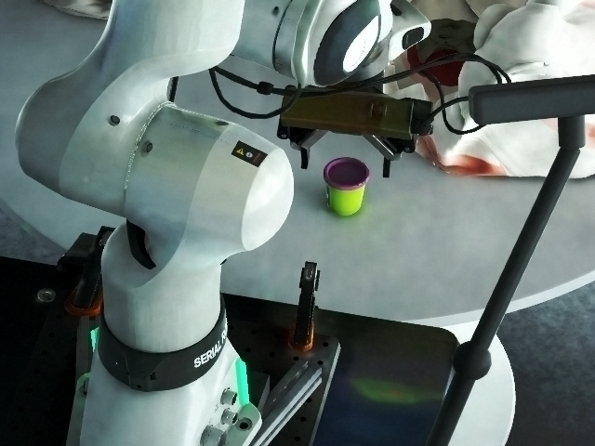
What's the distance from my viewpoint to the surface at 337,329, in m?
Maybe 2.51 m.
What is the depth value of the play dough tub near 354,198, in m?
The play dough tub near 354,198 sits about 2.69 m away.
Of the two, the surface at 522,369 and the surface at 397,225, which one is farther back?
The surface at 522,369 is deeper.
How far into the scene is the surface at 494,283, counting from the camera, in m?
Approximately 2.64 m.
